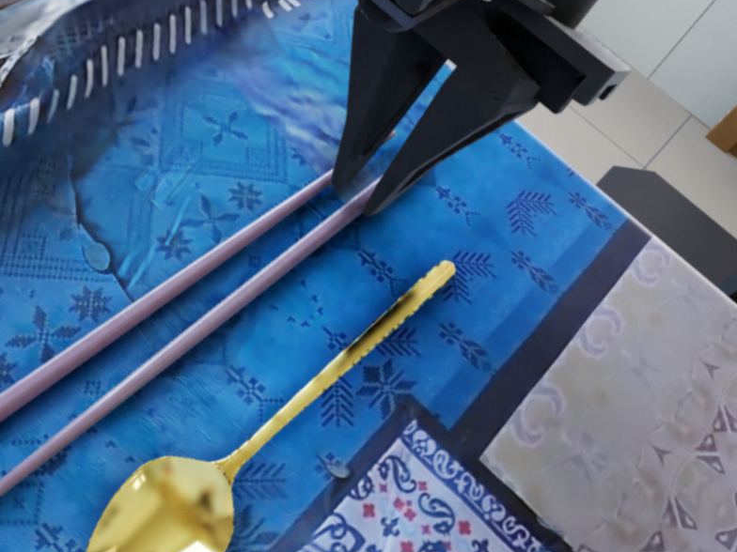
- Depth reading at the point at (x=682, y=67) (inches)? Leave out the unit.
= 69.7
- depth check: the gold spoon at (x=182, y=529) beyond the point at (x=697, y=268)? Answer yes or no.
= No
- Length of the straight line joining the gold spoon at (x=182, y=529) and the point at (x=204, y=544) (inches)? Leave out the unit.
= 0.3
